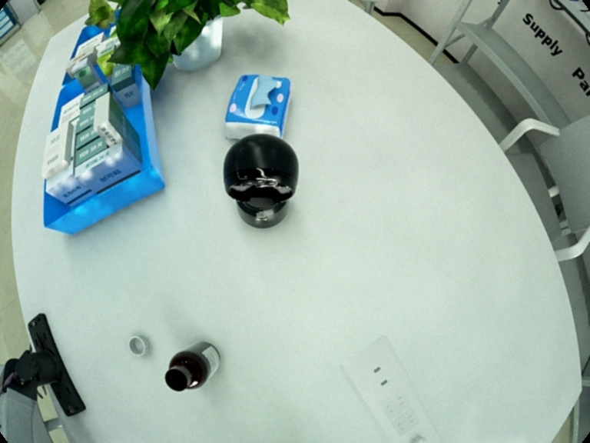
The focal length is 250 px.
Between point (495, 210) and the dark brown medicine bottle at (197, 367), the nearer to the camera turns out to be the dark brown medicine bottle at (197, 367).
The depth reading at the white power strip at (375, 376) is 0.311 meters.
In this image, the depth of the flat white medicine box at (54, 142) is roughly 0.277 meters.
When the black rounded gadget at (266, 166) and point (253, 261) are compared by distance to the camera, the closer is the black rounded gadget at (266, 166).
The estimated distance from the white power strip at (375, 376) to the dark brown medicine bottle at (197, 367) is 0.253 meters.
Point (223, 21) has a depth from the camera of 0.529 meters.
